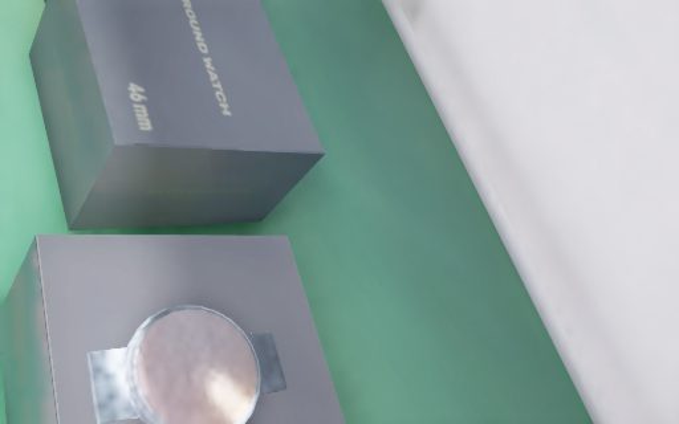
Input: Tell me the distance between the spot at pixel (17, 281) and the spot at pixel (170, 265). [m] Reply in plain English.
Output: ~0.048 metres
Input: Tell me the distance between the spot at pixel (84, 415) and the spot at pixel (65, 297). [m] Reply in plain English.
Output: ~0.034 metres
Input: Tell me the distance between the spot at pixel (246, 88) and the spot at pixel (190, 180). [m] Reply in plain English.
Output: ~0.048 metres
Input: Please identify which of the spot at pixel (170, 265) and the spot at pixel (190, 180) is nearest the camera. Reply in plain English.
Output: The spot at pixel (170, 265) sits closer.
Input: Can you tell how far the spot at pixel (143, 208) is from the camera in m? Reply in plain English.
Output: About 0.257 metres.
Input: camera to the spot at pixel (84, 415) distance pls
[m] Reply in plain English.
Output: It's 0.162 metres away.
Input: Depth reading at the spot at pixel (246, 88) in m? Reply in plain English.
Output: Maybe 0.265 metres.
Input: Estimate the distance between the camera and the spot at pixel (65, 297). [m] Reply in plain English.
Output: Its depth is about 0.176 metres.
